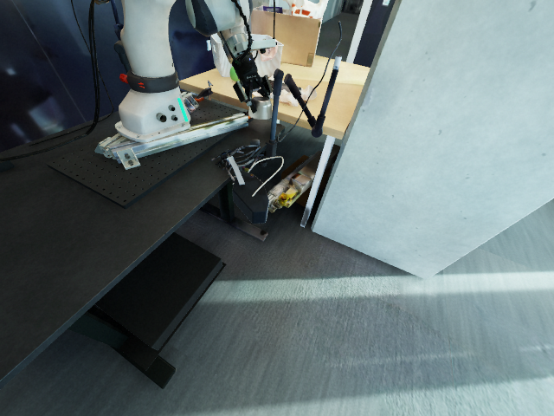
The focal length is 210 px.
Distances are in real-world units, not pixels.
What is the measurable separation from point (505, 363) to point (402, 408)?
2.046ft

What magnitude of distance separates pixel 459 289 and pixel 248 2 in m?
1.74

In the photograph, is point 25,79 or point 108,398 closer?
point 108,398

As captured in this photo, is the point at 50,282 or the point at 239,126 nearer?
the point at 50,282

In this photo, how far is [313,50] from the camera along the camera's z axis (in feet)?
4.78

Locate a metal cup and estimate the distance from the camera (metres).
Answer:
(263, 111), 0.733 metres

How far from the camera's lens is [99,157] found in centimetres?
61.3

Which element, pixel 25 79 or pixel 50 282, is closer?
pixel 50 282

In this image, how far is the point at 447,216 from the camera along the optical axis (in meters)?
0.96

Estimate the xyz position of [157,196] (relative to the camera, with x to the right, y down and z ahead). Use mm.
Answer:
(-317, -31, 551)

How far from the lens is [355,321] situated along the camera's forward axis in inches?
42.63

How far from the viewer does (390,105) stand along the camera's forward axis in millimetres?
773

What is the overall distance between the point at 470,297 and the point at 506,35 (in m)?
1.32

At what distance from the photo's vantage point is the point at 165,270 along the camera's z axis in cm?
103.6

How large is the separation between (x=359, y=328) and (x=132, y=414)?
1.02 metres

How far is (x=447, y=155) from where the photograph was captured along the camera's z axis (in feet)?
2.63

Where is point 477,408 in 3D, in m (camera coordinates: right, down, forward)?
(0.868, 0.868, 0.896)

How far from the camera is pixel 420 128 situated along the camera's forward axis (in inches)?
30.78
